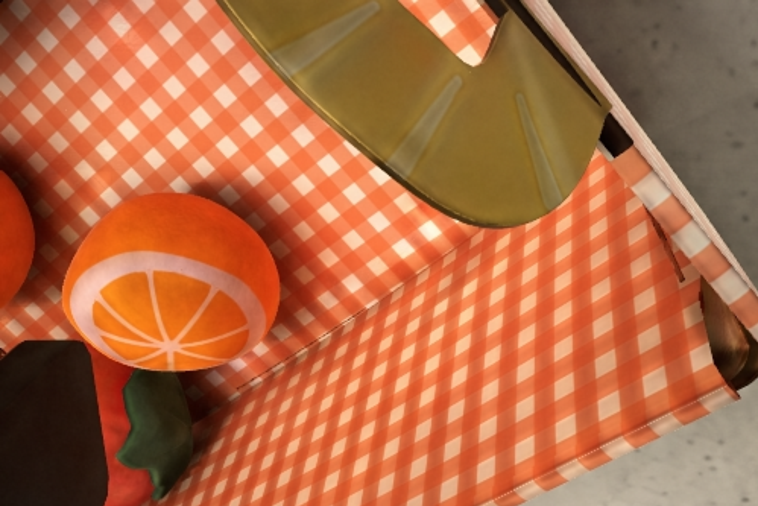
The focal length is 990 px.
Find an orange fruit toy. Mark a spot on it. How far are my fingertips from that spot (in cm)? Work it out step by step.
Where the fingertips would meet: at (462, 367), depth ≈ 12.7 cm
Orange fruit toy: at (145, 275), depth ≈ 25.0 cm
Forward = object depth − fingertip depth = 25.0 − 12.7 = 12.3 cm
Right of the fingertips ≈ -8.3 cm
Down from the fingertips ≈ -1.5 cm
Total distance = √(forward² + right² + down²) = √(12.3² + (-8.3)² + (-1.5)²) = 14.9 cm
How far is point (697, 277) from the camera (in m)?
0.189
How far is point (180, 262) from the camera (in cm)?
25.1
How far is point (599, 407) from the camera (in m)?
0.189
